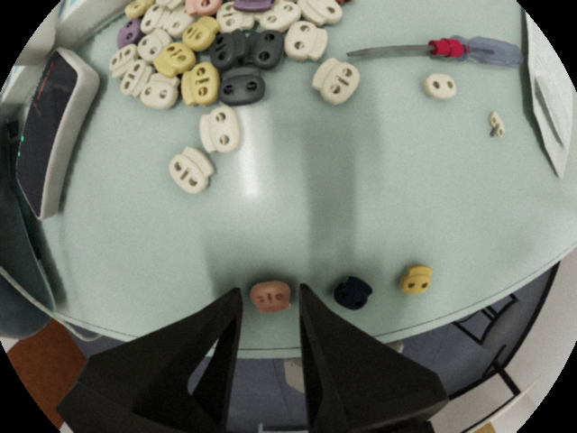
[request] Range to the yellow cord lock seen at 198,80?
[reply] 7.1 centimetres.
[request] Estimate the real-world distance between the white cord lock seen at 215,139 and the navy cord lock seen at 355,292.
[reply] 9.3 centimetres.
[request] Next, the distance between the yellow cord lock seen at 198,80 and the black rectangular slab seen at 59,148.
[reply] 9.2 centimetres.
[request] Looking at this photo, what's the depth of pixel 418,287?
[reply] 9.7 centimetres.
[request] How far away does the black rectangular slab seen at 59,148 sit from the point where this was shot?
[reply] 6.7 centimetres.
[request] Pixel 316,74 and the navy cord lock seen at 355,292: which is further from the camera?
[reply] The navy cord lock seen at 355,292.
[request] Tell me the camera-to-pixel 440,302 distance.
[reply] 10.9 centimetres.
